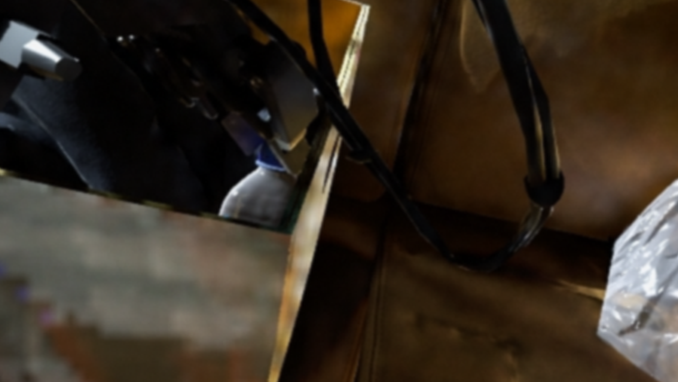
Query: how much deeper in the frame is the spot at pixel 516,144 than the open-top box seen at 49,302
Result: Approximately 22.9 centimeters.
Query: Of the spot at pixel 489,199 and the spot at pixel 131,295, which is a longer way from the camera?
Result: The spot at pixel 489,199, I'd say.
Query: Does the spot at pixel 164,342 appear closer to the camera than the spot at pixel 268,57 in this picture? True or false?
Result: False.
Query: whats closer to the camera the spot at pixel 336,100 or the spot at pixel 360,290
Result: The spot at pixel 336,100 is the nearer one.
